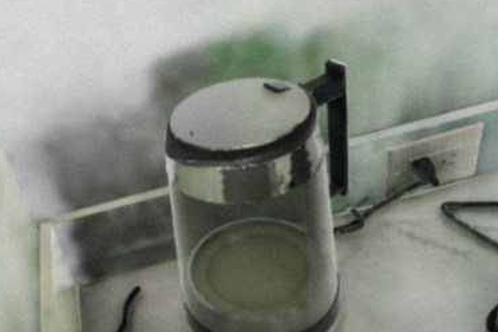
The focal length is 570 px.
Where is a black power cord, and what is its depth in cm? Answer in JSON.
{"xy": [453, 202], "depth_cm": 70.0}
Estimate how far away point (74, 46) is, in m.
0.543
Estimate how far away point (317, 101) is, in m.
0.521
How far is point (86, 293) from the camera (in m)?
0.699
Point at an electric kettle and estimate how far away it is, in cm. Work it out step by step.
Location: (276, 238)
Opposite edges: (172, 212), (330, 207)
Size in pixels = √((330 - 172)² + (212 - 207)²) = 158 px
True size ≈ 14.1 cm
Depth = focal length × true size / size in pixels = 570 × 14.1 / 158 = 50.9 cm
